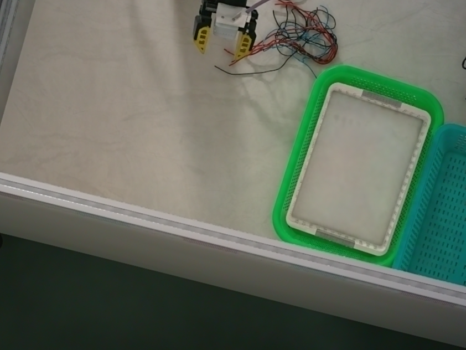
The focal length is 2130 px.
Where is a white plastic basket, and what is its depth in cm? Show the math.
Position in the image: (374, 145)
Endpoints: (334, 241), (382, 95)
Apparent span = sqrt((382 - 334)**2 + (241 - 95)**2) = 154 px
Physical span ~ 30.0 cm
Depth = focal length * physical span / apparent span = 2130 * 30.0 / 154 = 414.9 cm
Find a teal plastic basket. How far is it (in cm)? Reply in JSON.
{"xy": [418, 207], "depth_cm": 415.2}
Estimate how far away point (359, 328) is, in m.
4.977
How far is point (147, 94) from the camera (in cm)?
429.8
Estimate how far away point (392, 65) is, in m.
4.290
